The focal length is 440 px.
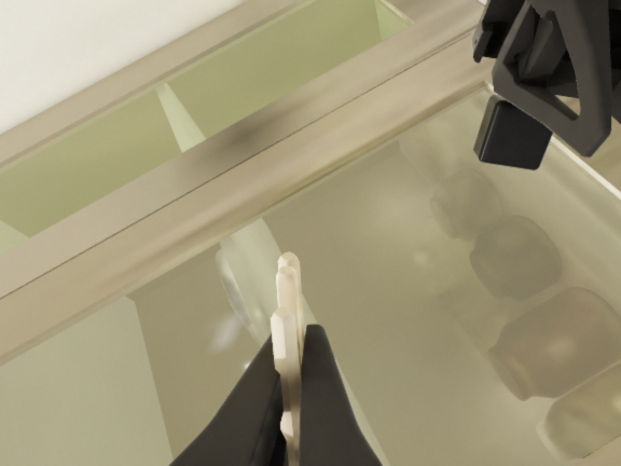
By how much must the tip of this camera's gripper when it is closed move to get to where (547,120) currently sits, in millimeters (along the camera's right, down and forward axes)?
(106, -73, 95)

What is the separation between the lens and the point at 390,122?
600 millimetres

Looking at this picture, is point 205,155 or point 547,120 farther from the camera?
point 205,155

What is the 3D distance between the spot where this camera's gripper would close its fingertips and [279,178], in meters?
0.52

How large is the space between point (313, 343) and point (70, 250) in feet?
2.19

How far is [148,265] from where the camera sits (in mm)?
597

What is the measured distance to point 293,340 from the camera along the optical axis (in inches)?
2.67

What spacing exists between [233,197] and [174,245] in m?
0.10

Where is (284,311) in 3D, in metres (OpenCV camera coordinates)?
(-0.004, 0.012, 0.066)

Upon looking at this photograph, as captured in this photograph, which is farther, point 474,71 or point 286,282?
point 474,71

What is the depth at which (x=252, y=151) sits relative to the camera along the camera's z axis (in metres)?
0.65

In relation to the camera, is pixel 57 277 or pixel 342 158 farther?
pixel 57 277

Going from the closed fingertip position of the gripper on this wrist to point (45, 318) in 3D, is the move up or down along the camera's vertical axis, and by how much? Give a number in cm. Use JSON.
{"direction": "down", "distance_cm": 9.0}

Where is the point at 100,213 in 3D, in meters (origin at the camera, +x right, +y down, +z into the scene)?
(-0.312, -0.030, 0.675)

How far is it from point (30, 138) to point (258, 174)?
0.49 m

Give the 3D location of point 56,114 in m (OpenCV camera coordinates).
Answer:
(-0.471, -0.220, 0.846)

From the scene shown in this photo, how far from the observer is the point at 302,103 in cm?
67.1

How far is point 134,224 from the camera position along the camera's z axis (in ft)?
2.11

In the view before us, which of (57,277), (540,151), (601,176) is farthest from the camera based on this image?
(57,277)

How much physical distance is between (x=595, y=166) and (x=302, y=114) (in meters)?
0.39

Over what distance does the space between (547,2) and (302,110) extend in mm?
503

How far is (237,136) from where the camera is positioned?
2.212 feet

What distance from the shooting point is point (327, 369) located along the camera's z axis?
72 mm

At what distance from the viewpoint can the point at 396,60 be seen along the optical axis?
65.9 cm

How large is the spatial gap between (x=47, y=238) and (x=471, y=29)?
70.5 cm

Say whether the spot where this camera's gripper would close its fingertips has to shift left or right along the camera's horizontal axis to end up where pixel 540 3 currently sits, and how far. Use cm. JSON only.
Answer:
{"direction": "right", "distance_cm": 10.0}

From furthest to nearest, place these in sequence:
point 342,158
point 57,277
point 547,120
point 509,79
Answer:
1. point 57,277
2. point 342,158
3. point 509,79
4. point 547,120
